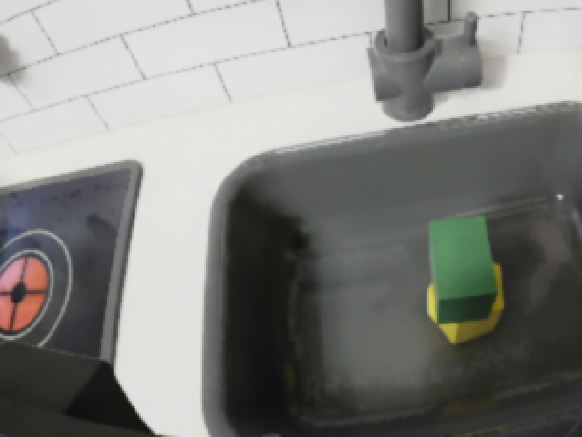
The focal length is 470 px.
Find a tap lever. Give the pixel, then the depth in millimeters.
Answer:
(470, 73), 228 millimeters

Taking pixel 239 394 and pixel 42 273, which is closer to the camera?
pixel 239 394

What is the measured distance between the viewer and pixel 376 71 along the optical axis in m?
0.23

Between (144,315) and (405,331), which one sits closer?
(144,315)

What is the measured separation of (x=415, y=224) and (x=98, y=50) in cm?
23.0

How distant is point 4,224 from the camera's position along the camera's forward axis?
0.977 ft

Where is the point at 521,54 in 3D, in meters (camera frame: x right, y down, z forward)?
(0.151, -0.107, 0.266)

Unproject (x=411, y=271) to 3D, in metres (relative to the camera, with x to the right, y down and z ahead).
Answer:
(0.073, 0.033, 0.277)

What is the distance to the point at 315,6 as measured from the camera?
0.794ft

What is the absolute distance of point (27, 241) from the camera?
0.927 feet

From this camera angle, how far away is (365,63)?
0.28 m

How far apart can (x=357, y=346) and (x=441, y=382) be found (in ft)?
0.17

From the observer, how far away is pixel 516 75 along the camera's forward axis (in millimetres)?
258

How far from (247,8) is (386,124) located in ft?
0.35

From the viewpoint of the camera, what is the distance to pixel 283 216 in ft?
0.96

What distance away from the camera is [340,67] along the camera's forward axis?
0.28m

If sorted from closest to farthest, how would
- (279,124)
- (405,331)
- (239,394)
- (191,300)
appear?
(239,394) < (191,300) < (405,331) < (279,124)

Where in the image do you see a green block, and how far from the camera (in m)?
[458,287], 0.187 m

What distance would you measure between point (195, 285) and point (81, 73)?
0.16m
